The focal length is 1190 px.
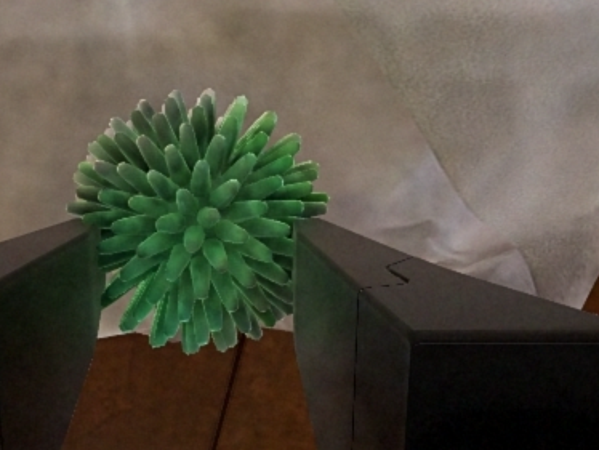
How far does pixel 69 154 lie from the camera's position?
21.5 centimetres

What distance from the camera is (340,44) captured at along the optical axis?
0.201m

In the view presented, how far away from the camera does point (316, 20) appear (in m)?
0.197

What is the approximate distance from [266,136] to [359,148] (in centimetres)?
5.9

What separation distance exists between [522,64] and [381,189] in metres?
0.039

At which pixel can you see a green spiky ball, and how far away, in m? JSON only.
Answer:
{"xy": [217, 271], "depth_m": 0.166}

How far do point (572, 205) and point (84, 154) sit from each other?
97mm

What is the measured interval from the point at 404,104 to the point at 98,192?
66mm

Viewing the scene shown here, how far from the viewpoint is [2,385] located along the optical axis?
124mm

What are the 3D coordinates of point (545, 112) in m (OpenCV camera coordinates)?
(0.044, -0.020, 0.212)

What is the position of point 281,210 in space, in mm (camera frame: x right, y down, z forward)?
(-3, -2, 165)

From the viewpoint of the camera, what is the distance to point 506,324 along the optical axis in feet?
0.338

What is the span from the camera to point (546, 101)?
210mm

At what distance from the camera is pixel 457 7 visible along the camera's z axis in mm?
193

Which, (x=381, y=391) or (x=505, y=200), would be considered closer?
(x=381, y=391)

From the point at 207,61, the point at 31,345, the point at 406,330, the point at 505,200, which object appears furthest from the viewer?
the point at 505,200

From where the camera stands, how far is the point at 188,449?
0.321m
